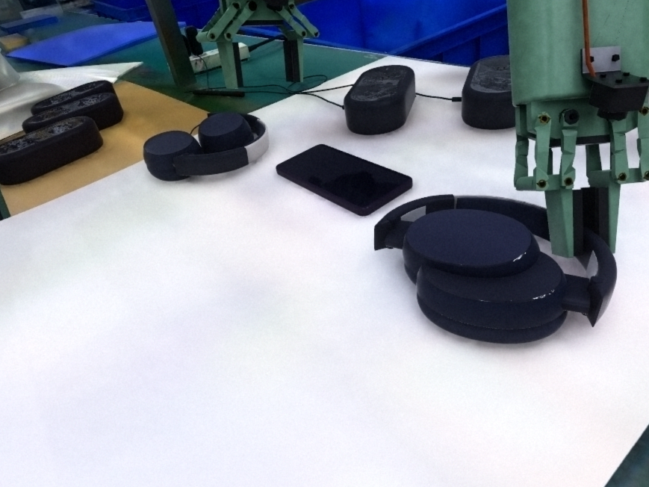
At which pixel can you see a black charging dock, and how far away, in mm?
[385, 95], 603 mm

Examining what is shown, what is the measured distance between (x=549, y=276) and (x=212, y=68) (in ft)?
3.234

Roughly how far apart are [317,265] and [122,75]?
41.80 inches

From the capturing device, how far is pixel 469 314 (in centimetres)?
29.6

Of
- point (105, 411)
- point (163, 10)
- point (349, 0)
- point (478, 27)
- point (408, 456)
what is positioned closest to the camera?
point (408, 456)

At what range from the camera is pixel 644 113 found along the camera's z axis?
1.033 ft

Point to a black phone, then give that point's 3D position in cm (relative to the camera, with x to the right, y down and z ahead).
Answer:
[368,195], at (4.7, -5.1, 46.9)

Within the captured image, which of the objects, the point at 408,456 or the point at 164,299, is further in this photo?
the point at 164,299

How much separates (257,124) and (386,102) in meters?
0.196

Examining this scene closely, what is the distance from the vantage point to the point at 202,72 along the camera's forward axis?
3.486 ft

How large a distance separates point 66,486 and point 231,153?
0.394 metres

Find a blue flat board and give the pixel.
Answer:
(57,54)

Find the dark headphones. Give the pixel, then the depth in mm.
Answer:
(468, 252), 316 mm

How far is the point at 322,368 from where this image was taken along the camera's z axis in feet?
1.038

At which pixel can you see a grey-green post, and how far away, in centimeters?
(165, 34), 92.7 centimeters

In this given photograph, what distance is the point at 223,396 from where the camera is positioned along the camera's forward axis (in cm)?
31.1

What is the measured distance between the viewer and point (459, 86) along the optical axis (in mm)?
710

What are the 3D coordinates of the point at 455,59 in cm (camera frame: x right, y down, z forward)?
(33.4, -47.0, 112.9)

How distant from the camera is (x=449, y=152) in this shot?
0.540 metres

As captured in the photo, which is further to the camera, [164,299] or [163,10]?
[163,10]

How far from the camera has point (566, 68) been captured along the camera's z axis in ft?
0.996

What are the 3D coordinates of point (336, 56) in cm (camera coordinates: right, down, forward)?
(2.7, -42.2, 99.9)
